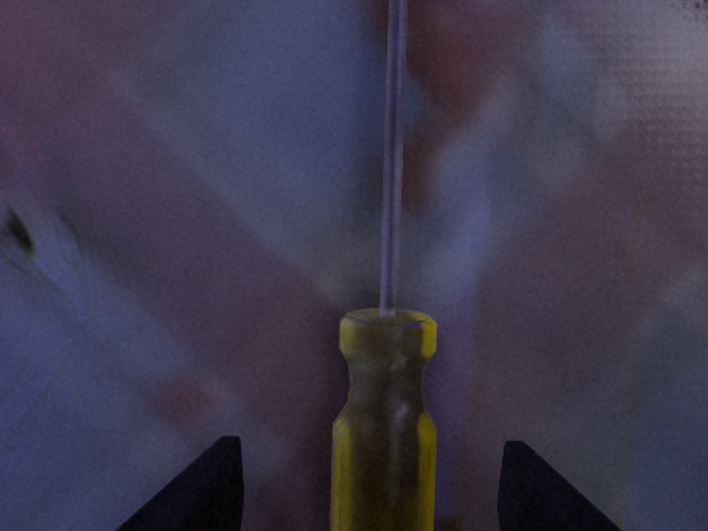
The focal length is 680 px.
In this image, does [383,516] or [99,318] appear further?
[99,318]

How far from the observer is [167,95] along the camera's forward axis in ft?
0.448

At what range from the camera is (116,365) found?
143 mm

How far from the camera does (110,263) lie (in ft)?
0.463

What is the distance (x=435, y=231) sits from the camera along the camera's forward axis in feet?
0.455

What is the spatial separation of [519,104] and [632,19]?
27 mm

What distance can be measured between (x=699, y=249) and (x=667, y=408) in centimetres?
3.4

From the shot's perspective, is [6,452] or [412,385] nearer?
[412,385]

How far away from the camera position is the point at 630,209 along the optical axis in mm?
136

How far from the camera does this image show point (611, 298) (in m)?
0.139

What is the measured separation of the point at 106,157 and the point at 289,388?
0.060 m

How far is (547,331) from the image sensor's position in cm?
14.1

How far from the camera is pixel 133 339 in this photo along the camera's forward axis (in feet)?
0.468

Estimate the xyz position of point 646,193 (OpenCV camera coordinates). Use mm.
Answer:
(59, -15, 135)

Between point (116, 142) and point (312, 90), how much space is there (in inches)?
1.60

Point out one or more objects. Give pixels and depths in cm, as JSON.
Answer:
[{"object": "yellow screwdriver", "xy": [383, 392], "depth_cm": 12.2}]

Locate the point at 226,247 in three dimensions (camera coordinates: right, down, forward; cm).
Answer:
(-2.6, -0.4, 14.0)
